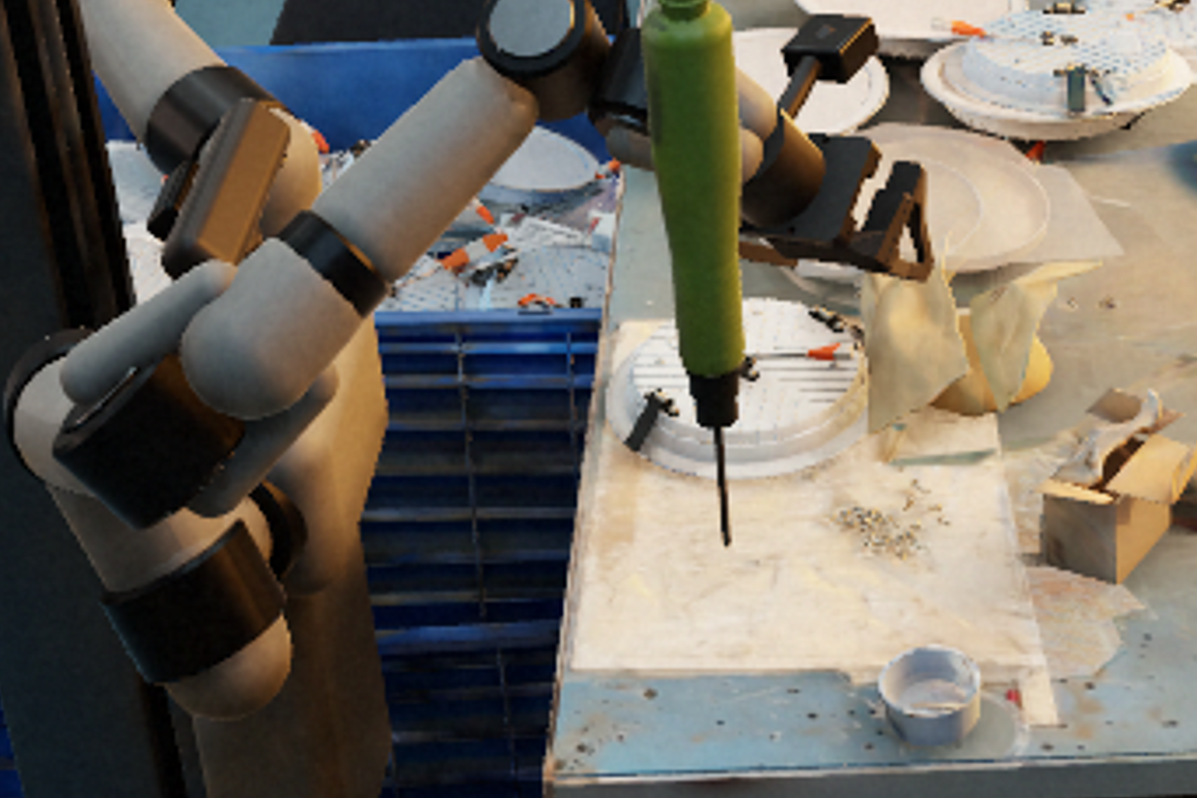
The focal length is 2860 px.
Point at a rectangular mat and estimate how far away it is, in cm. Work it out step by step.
Pixel: (649, 523)
Edge pixels: (592, 519), (1105, 581)
Apparent span = sqrt((1105 - 592)**2 + (581 - 519)**2) = 517 px
True span ~ 30.7 cm
Distance = focal length * true span / apparent span = 2860 * 30.7 / 517 = 169.8 cm
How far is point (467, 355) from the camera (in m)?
2.240
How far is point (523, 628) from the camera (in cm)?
234.9
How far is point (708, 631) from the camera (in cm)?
160.2
